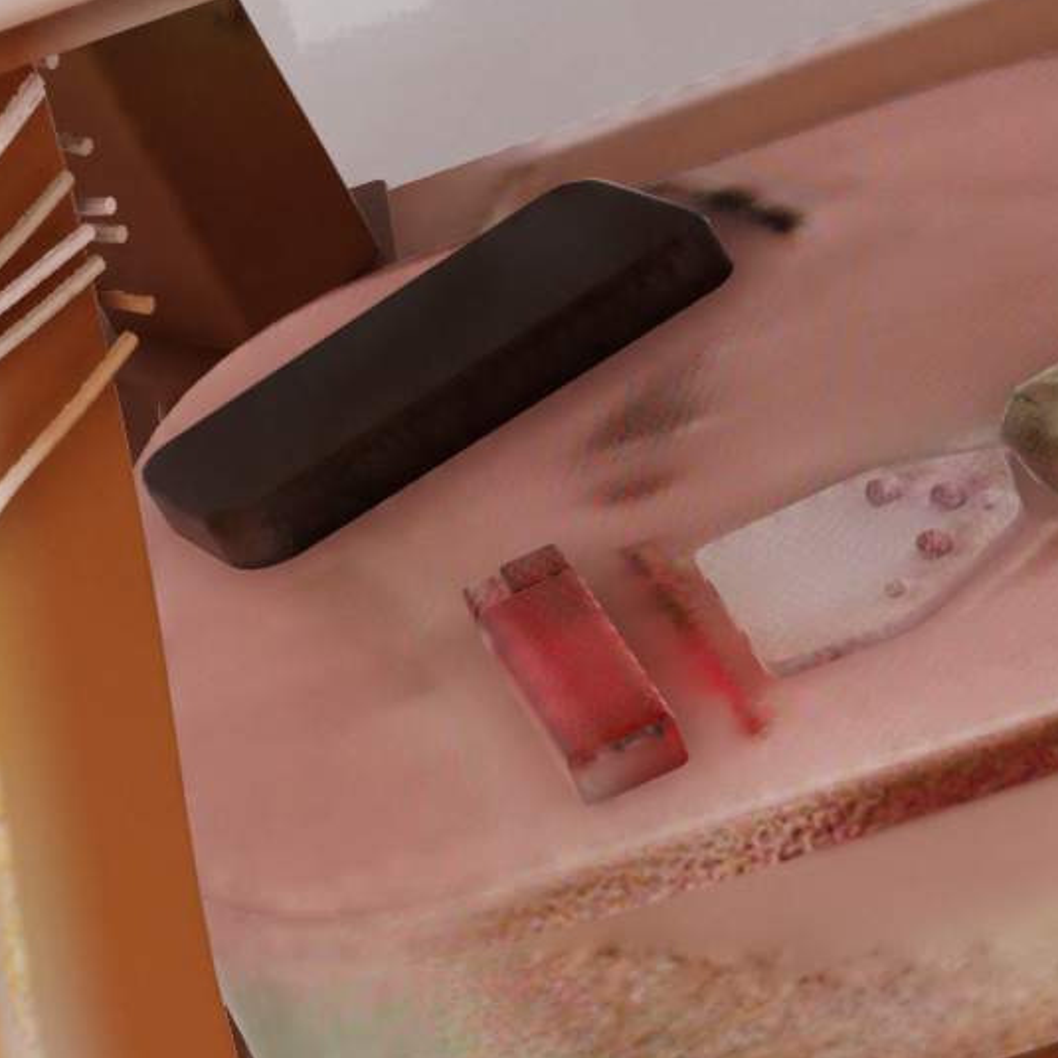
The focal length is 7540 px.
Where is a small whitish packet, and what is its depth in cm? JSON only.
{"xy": [809, 572], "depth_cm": 138.3}
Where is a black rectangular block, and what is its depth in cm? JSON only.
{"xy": [315, 430], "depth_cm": 147.4}
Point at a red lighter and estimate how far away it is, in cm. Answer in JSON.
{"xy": [560, 651], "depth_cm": 137.4}
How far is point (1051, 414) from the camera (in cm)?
138.4
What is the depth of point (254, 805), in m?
1.384
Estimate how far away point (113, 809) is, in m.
1.211
